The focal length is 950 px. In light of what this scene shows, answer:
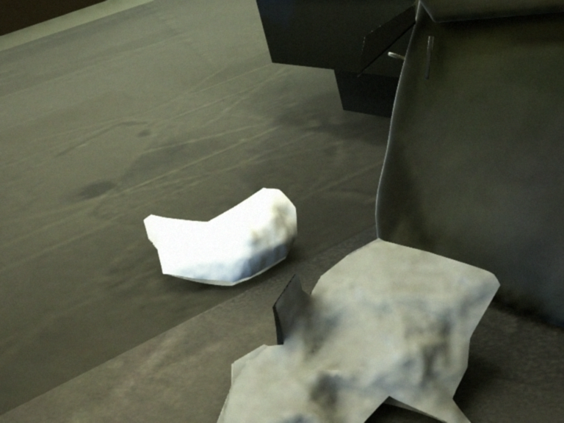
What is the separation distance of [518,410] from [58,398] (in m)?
0.374

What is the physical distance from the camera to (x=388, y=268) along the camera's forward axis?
0.674 metres

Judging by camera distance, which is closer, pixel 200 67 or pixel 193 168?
pixel 193 168

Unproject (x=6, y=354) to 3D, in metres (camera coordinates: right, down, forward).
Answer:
(-0.256, 0.133, 0.881)

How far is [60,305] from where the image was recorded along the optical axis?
95.5 cm

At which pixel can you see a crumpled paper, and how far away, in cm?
[257,220], 88.7 cm

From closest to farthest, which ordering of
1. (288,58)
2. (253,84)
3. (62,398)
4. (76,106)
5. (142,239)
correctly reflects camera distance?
1. (62,398)
2. (142,239)
3. (288,58)
4. (253,84)
5. (76,106)

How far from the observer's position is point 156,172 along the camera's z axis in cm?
129.7

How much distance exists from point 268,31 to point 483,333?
665 millimetres

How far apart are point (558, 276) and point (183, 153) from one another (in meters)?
0.765

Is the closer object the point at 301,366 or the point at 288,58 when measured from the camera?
the point at 301,366

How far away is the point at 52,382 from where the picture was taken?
0.807 m

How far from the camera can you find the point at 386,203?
83.2 cm

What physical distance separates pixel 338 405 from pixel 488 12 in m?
0.326

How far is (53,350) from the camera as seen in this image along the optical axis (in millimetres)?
864

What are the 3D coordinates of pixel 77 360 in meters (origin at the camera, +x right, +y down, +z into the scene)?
(-0.180, 0.131, 0.835)

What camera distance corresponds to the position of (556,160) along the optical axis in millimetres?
682

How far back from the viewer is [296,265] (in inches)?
35.54
